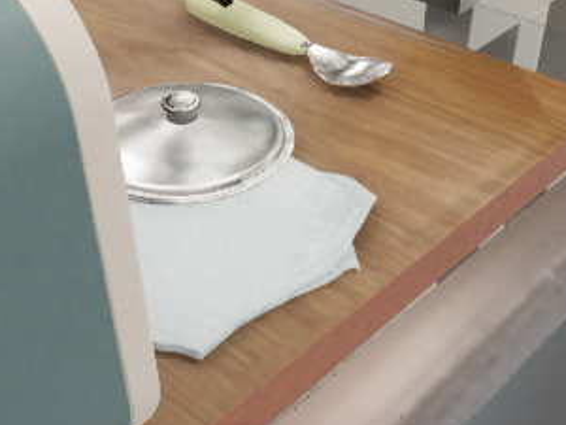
Question: how far away is the spoon near <340, 67> from the camera in this shot
(Unit: mm)
Answer: 439 millimetres

Question: Which one's nearer, the light blue cloth near <216, 274> or the silver pot lid near <195, 138>?
Answer: the light blue cloth

Question: Which is at a greater distance from the camera, the surface at <204, 354> or the surface at <227, 106>?
Answer: the surface at <227, 106>

Question: Along the viewing direction, how far away is the surface at <178, 223> (mm)?
Answer: 335 millimetres

Question: Need depth of the surface at <134, 104> from the camera. (Unit: mm)
Answer: 392 millimetres

